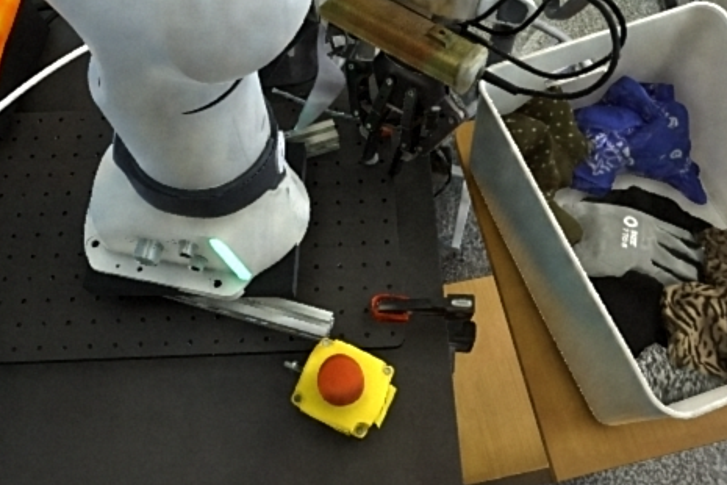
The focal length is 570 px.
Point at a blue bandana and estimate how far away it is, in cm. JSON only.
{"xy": [638, 135], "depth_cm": 69.0}
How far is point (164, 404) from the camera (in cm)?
56.3
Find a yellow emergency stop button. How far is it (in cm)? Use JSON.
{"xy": [361, 384], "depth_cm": 46.5}
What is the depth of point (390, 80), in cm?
56.4
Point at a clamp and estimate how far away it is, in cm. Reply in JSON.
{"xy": [460, 338], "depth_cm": 62.5}
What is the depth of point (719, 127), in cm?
67.6
